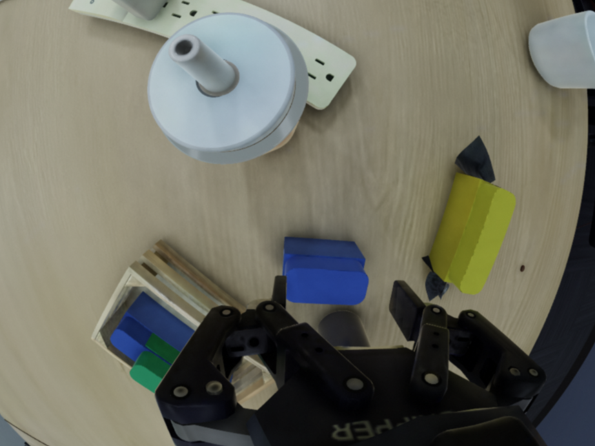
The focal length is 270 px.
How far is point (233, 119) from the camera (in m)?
0.061
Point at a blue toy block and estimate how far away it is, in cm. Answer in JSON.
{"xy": [334, 275], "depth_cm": 18.7}
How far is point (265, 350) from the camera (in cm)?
11.9
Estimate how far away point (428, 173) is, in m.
0.214
